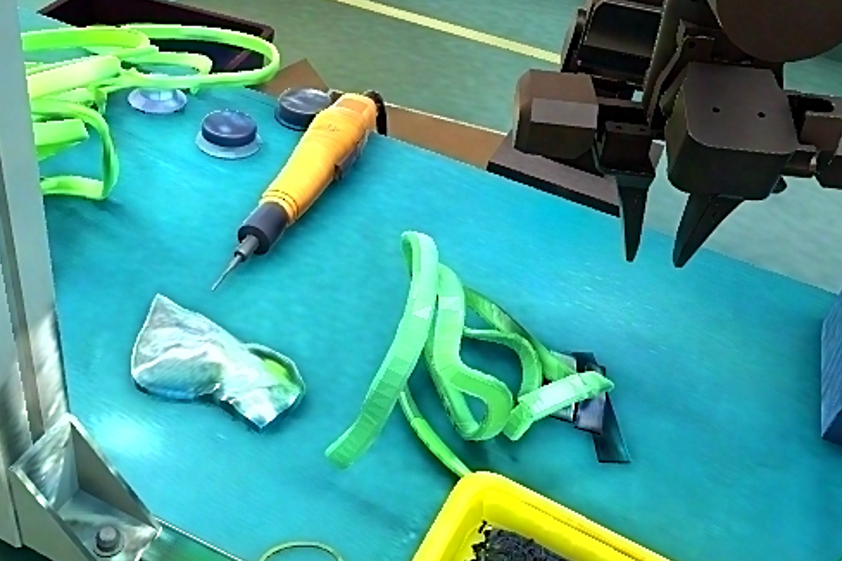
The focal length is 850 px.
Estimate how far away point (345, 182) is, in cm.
71.3
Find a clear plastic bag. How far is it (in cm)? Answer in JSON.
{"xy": [163, 356], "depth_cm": 51.1}
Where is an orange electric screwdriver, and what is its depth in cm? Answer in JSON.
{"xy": [344, 121], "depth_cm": 71.8}
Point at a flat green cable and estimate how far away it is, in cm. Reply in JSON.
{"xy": [425, 264], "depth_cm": 43.2}
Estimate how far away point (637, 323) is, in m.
0.616
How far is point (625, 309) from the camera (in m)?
0.627
